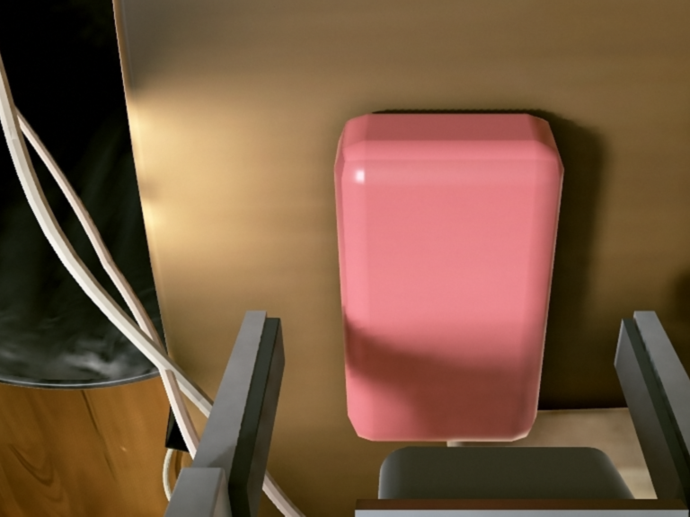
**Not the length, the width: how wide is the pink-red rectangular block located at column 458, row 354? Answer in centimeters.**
approx. 4.3 cm

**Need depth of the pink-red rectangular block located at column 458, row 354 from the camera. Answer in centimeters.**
approx. 18.2 cm

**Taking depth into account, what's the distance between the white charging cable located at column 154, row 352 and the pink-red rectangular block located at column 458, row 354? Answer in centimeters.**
approx. 7.8 cm

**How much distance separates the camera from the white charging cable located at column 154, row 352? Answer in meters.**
approx. 0.207 m

